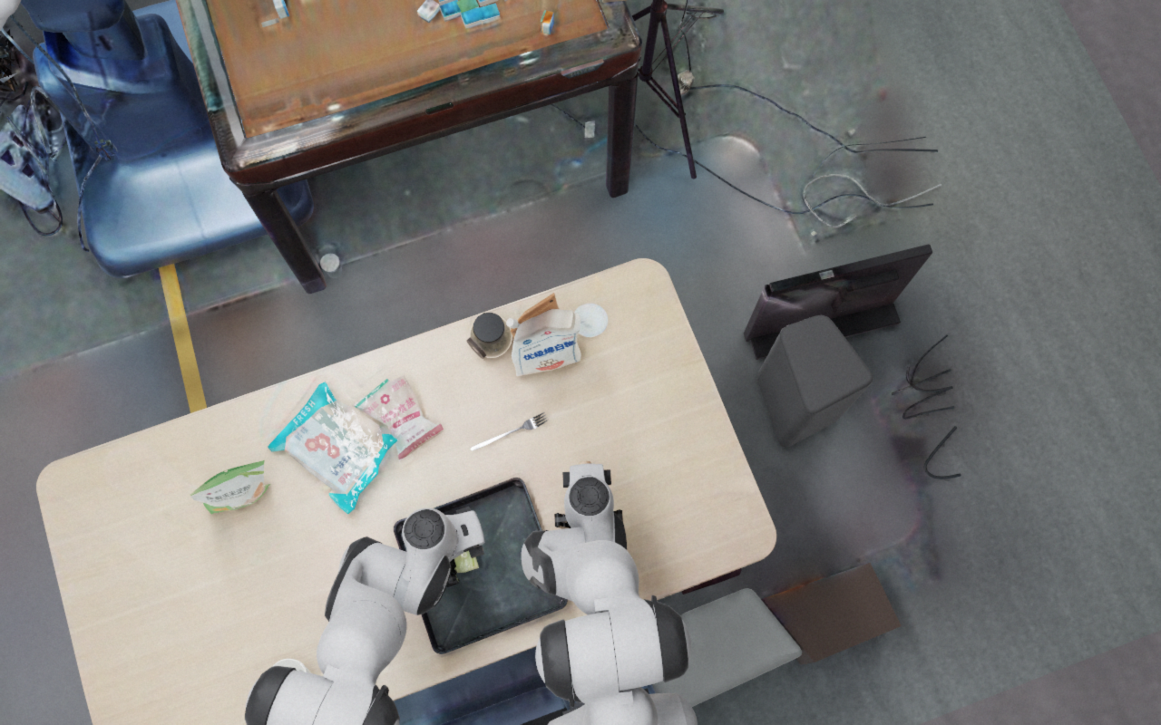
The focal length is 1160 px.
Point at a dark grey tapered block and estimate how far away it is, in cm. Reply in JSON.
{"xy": [828, 372], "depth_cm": 280.3}
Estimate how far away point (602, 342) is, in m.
2.462
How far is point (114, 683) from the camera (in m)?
2.261
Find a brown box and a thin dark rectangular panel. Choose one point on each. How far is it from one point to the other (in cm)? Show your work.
Brown box: pixel (831, 600), depth ≈ 286.0 cm
Thin dark rectangular panel: pixel (865, 298), depth ≈ 302.9 cm
Gap in the image plane ≈ 76.5 cm
Depth gap = 302.9 − 286.0 = 16.9 cm
Straight-line distance = √(gap in the image plane² + depth gap²) = √(76.5² + 16.9²) = 78.3 cm
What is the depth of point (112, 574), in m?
2.321
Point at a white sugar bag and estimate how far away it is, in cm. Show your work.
Pixel: (551, 348)
Edge pixels: (512, 346), (576, 335)
Span in pixels = √((576 − 512)² + (346 − 335)²) = 65 px
Real span ≈ 13.5 cm
Depth = focal length × real span ÷ span in pixels = 1160 × 13.5 ÷ 65 = 240.9 cm
